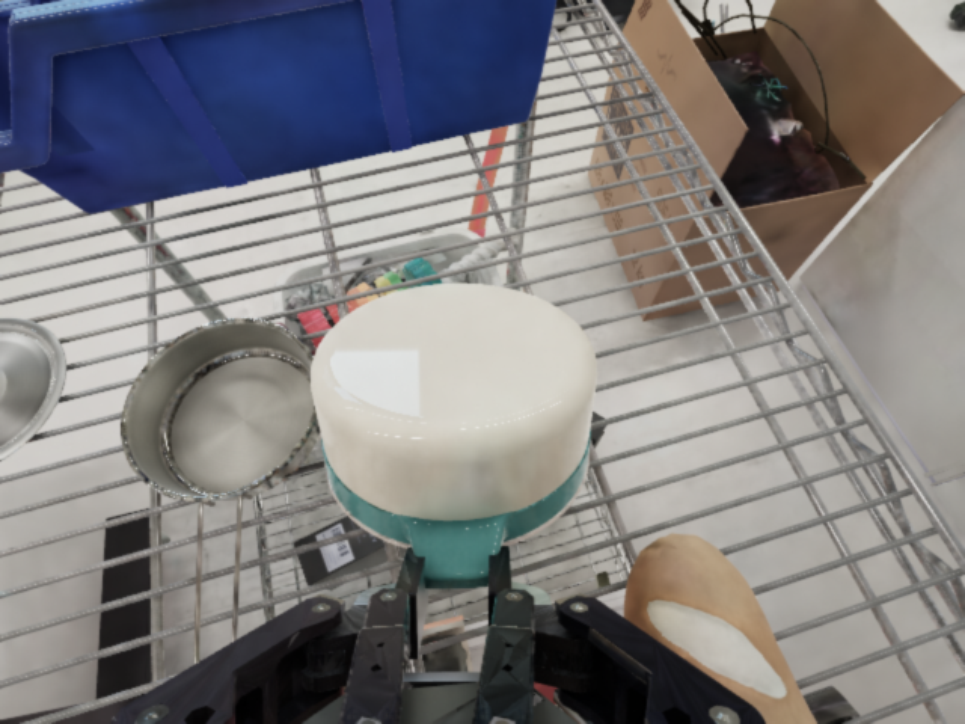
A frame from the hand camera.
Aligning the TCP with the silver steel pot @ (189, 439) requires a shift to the left.
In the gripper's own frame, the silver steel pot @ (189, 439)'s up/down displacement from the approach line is 3.1cm up.
